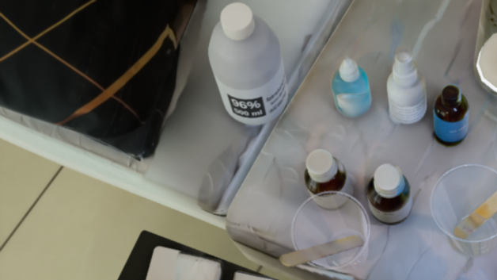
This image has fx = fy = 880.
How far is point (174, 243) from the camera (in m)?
0.881
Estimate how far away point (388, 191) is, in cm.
79.8
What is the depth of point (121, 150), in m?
0.955
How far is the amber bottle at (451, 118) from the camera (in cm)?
85.5
